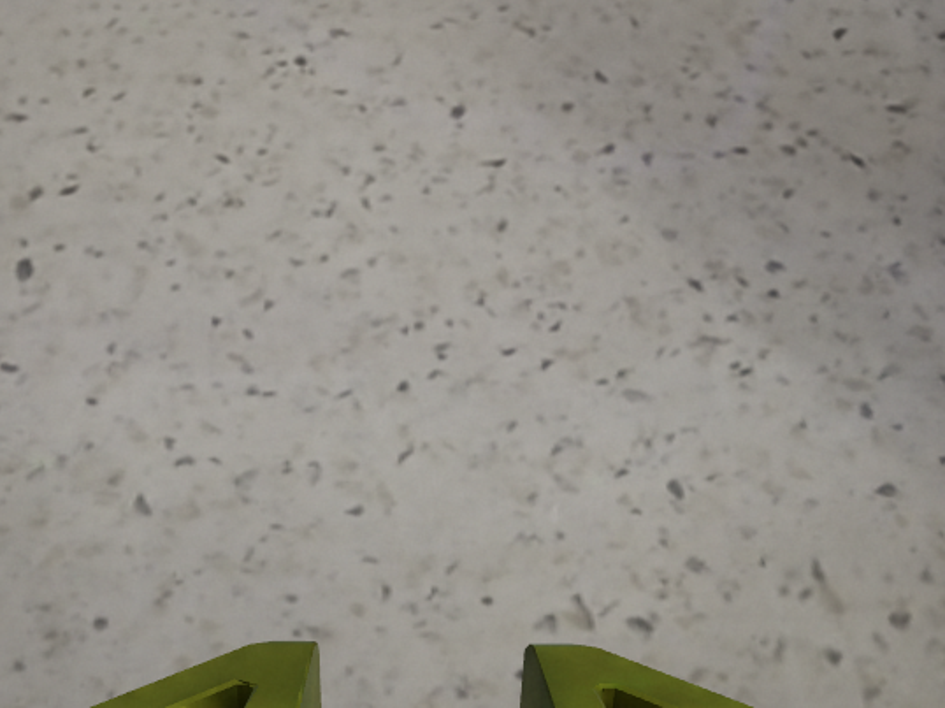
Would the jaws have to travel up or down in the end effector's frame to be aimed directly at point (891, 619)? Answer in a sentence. For pointing at point (891, 619), the required vertical shift in gripper coordinates is down.
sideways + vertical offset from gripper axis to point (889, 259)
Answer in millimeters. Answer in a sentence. In gripper coordinates, pointing the fingers straight at point (889, 259) calls for a shift of 96 mm right and 47 mm down.
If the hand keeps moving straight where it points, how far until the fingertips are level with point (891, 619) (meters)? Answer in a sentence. Along the gripper's pointing direction, point (891, 619) lies ahead of the fingertips by 0.086 m.
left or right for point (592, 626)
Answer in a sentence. To line up with point (592, 626), the gripper must shift right.
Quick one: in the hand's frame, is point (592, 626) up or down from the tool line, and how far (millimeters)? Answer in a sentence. The up/down offset of point (592, 626) from the tool axis, in gripper coordinates, is 74 mm down.
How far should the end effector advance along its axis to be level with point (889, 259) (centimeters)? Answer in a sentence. The forward offset of point (889, 259) from the gripper's fingertips along the tool axis is 15.5 cm.
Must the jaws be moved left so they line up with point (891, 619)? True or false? False
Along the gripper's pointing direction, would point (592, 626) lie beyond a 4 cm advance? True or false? True
